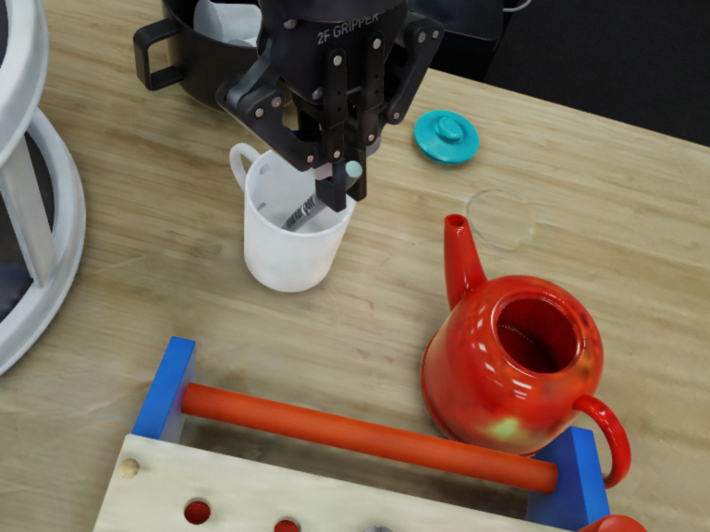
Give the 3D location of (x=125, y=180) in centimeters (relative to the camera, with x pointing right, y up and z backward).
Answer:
(-17.1, 6.4, -56.8)

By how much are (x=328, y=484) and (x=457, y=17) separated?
2.100 ft

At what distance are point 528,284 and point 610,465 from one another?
14.7 cm

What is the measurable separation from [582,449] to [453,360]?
0.298 feet

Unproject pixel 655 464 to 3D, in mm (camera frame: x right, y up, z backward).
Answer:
(208, -137, -528)

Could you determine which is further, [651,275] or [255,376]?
[651,275]

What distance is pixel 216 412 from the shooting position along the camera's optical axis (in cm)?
42.3

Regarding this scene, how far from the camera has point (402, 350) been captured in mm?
537

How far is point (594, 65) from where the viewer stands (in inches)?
77.17

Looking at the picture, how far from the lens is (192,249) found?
548 mm

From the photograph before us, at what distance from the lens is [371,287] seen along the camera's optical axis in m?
0.56

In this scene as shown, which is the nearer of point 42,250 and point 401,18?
point 401,18

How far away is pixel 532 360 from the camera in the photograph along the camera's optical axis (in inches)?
21.45

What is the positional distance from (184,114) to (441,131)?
20.9 centimetres

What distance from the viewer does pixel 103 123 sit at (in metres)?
0.59

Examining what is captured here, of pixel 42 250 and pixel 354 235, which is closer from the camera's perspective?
pixel 42 250

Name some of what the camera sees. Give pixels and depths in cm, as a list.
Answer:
- turquoise teapot lid (451, 132): 62.4 cm
- red teapot (474, 367): 45.4 cm

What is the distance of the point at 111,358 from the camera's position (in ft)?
1.62
